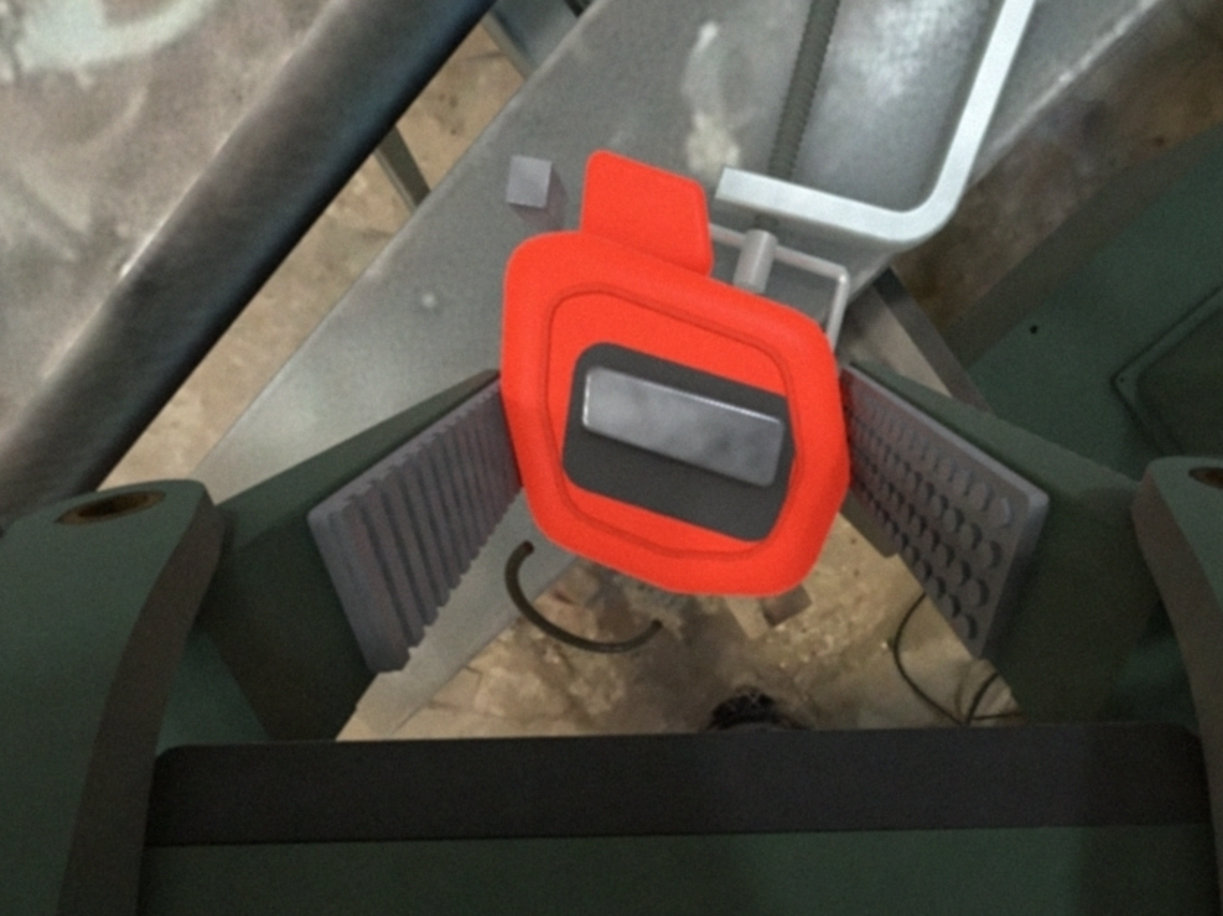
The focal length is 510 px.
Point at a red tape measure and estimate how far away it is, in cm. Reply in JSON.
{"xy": [739, 463], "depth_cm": 9.3}
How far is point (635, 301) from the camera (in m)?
0.089
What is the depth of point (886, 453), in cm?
8.4
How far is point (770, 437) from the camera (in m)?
0.092
